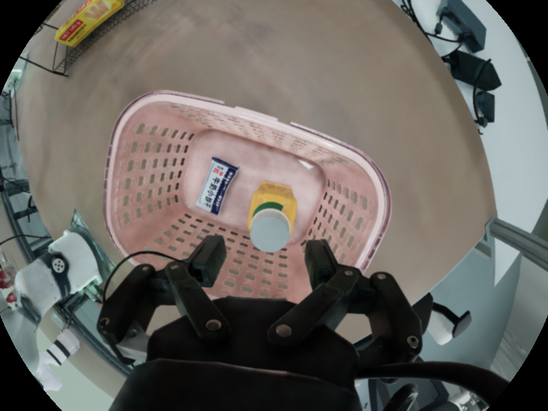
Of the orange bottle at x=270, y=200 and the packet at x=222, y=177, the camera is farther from the packet.
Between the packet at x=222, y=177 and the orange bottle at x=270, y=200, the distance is 12.1cm.
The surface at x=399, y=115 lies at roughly 30.1cm from the camera.
